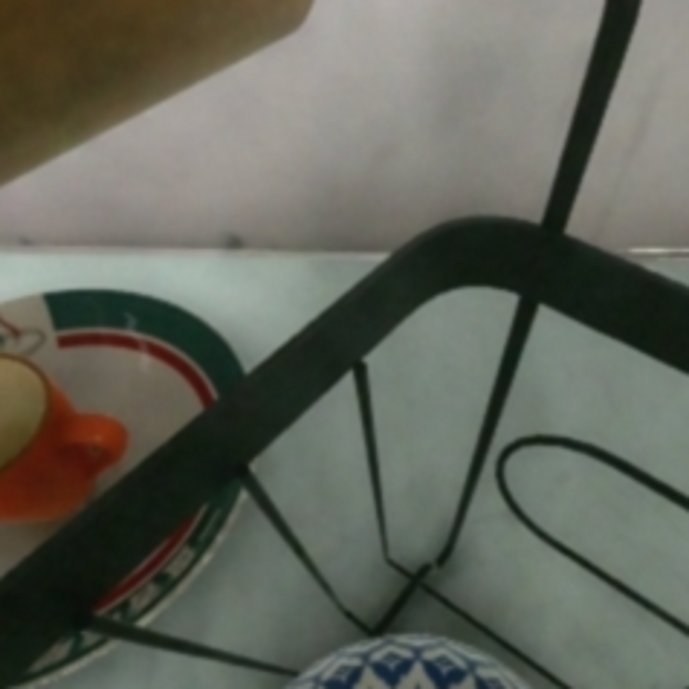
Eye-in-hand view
### How far is the surface at (30,10) from me, looking through this camera in cm? Answer in JSON.
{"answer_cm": 4.2}

### What's the range from the camera to the orange mug at (10,453) in cm? Answer in JSON.
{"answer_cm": 23.2}

### Which one is more distant from the lens: the surface at (128,395) or the surface at (105,510)? Answer in JSON.
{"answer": "surface at (128,395)"}

